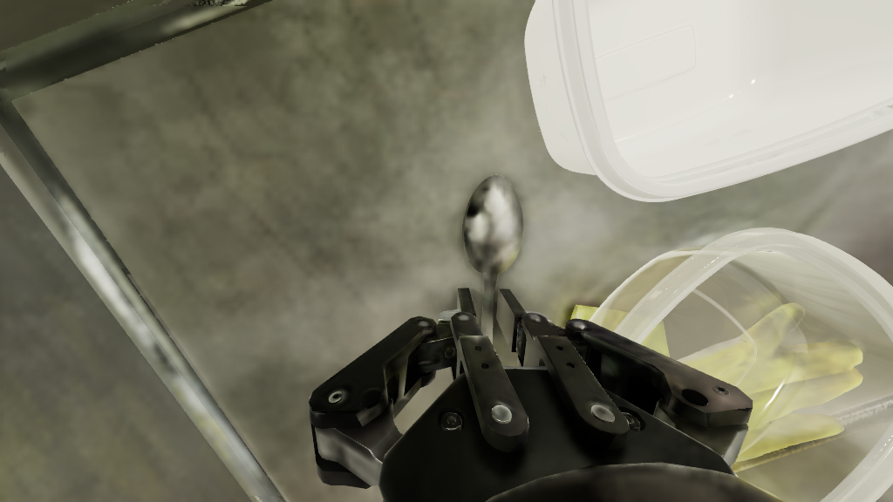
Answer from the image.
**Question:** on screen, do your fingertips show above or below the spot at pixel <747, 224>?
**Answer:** The fingertips appear below the spot at pixel <747, 224> in the image.

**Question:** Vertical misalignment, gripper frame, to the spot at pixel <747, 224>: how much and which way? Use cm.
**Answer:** Relative to where the jaws point in the wrist view, the spot at pixel <747, 224> is 5.0 cm up.

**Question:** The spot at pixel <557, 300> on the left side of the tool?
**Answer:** no

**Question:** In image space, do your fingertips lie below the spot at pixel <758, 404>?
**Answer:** No.

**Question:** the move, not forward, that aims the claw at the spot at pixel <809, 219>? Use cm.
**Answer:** The alignment correction needed for the spot at pixel <809, 219> in the tool frame is 22.1 cm right and 5.3 cm up.

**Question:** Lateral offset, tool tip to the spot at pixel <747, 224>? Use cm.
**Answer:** In the left-right direction, the spot at pixel <747, 224> is displaced from the claw by 17.8 cm right.

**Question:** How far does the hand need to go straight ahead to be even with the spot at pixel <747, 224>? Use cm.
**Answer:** Along the tool axis, the spot at pixel <747, 224> sits beyond the tool tip by 1.1 cm.

